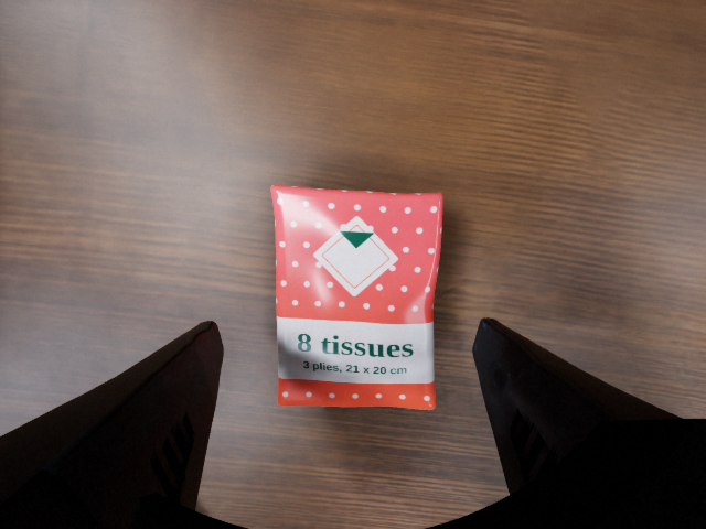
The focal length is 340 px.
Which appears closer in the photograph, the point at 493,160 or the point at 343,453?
the point at 493,160

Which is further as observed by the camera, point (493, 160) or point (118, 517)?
point (493, 160)

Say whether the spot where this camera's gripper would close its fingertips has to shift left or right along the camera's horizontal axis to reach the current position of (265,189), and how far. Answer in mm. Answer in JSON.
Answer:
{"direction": "left", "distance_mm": 33}

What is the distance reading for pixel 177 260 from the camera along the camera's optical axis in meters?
0.135

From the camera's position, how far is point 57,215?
0.426 ft

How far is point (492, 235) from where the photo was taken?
0.136 m

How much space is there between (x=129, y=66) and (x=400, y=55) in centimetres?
9.7

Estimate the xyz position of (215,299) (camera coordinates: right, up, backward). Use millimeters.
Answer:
(-56, -14, -138)

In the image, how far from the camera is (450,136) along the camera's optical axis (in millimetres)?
128

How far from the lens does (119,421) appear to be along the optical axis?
0.058 meters

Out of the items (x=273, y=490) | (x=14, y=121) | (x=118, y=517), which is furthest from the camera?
(x=273, y=490)

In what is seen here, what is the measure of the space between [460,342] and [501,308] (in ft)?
0.073

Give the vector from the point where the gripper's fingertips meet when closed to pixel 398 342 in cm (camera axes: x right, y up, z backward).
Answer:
(1.5, -0.1, -0.1)

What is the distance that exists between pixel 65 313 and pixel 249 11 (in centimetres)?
13.6

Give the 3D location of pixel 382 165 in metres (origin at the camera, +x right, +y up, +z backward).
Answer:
(0.011, 0.038, -0.130)

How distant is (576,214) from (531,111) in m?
0.044

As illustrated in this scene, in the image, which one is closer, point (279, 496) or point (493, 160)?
point (493, 160)

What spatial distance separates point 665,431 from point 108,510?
74 millimetres

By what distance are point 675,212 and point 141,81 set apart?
211mm

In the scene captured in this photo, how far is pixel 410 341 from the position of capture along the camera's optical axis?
11.0 cm

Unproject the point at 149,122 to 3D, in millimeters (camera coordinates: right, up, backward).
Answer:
(-75, 52, -124)

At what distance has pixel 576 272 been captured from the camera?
0.140 metres

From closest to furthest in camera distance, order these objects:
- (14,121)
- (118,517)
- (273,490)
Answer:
(118,517) → (14,121) → (273,490)

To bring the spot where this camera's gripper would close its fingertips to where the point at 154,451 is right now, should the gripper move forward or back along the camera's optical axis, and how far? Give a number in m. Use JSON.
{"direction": "back", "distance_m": 0.038}

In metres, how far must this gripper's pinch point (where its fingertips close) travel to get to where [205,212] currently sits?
0.075

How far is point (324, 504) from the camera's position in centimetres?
16.0

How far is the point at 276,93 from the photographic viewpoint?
0.405 feet
